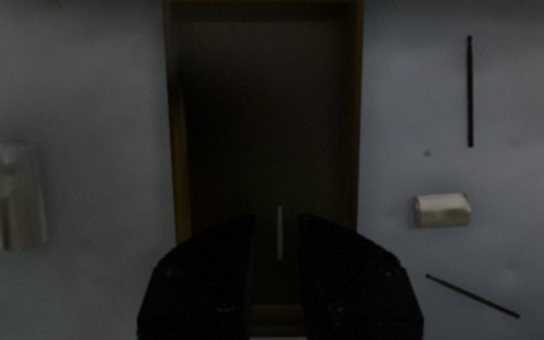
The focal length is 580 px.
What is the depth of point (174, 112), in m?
0.19
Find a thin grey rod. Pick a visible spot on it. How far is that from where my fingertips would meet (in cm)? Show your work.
Where the fingertips would meet: at (276, 247), depth ≈ 20.6 cm
Thin grey rod: at (281, 239), depth ≈ 22.3 cm
Forward = object depth − fingertip depth = 22.3 − 20.6 = 1.7 cm
Right of the fingertips ≈ 0.2 cm
Down from the fingertips ≈ -0.1 cm
Total distance = √(forward² + right² + down²) = √(1.7² + 0.2² + (-0.1)²) = 1.7 cm
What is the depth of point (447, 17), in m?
0.21
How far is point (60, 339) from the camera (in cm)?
24.4
